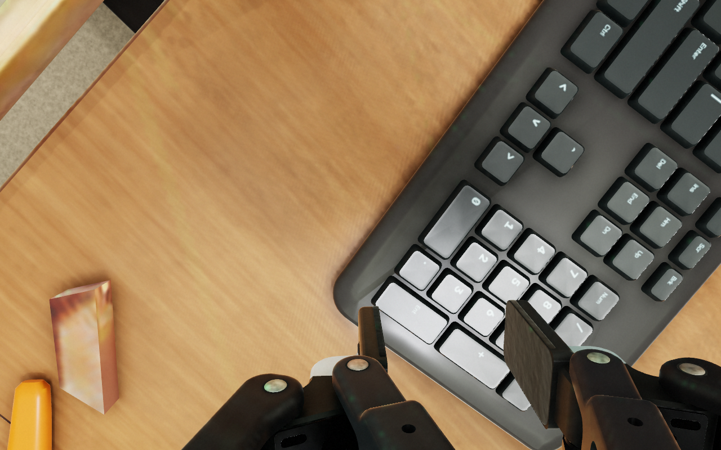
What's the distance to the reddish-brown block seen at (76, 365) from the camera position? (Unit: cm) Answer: It's 24.5 centimeters away.
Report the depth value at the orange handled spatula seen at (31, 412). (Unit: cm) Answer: It's 25.3 centimeters away.
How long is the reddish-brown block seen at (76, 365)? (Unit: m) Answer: Approximately 0.059 meters.
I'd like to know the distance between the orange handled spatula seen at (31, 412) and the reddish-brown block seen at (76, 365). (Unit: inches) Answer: Just about 1.5 inches.
